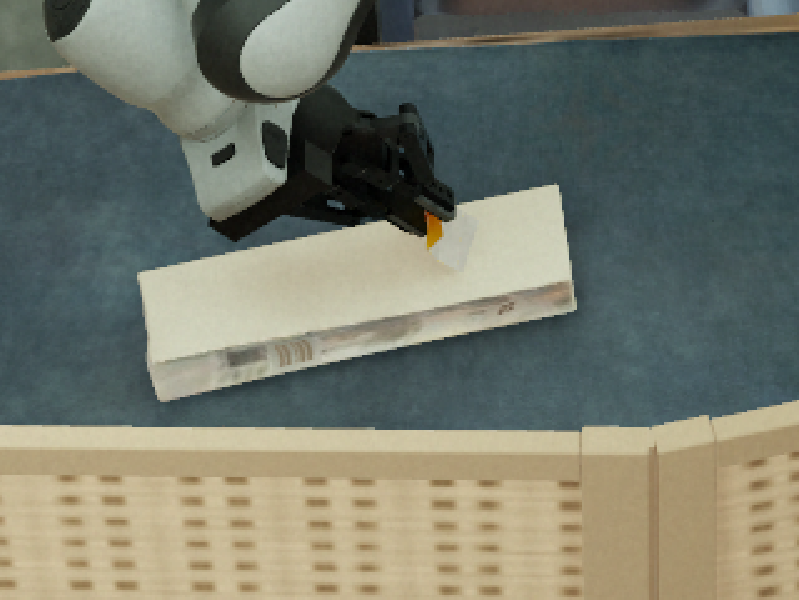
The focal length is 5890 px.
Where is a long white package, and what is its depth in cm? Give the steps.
Location: (335, 291)
Edge pixels: (147, 338), (566, 246)
Size in the image = sqrt((566 - 147)**2 + (338 - 246)**2) = 429 px
Physical size ~ 29.5 cm
Distance from the camera = focal length * physical size / size in the image = 5890 * 29.5 / 429 = 405.0 cm
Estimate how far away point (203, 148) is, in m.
3.898
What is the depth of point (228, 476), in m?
2.894
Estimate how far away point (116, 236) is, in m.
4.149
